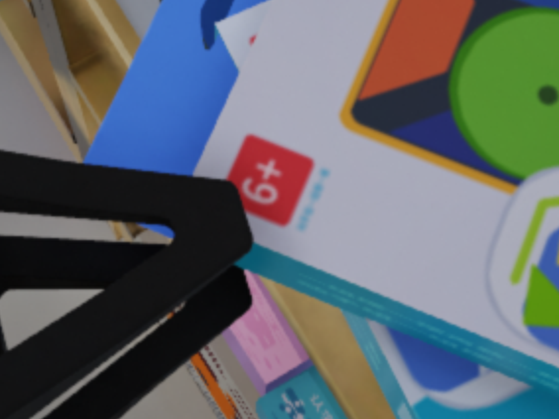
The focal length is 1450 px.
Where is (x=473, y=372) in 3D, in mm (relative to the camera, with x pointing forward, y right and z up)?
(327, 43, -36)

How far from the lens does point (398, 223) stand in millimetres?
311

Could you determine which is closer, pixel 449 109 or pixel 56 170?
pixel 56 170

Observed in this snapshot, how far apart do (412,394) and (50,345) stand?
0.091m

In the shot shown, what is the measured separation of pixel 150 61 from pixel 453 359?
10.0 centimetres

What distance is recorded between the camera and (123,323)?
0.913 ft

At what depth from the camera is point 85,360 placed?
0.898 feet

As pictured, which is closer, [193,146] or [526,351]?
[526,351]

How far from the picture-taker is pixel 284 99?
1.046ft

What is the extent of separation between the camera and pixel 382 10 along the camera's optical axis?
0.326 m

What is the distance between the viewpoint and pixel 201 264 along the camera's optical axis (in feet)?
0.936

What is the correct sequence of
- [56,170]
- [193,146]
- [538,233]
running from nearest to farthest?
[56,170] → [538,233] → [193,146]

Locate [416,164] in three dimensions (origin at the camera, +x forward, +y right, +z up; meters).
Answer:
(0.315, 0.030, 0.010)

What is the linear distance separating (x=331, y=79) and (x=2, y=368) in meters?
0.100

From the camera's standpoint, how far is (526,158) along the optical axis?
1.037 feet

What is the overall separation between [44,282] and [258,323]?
1.610 feet

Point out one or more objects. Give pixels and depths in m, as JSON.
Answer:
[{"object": "teal puzzle box", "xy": [516, 113], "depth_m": 0.319}]

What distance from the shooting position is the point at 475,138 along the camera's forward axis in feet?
1.041
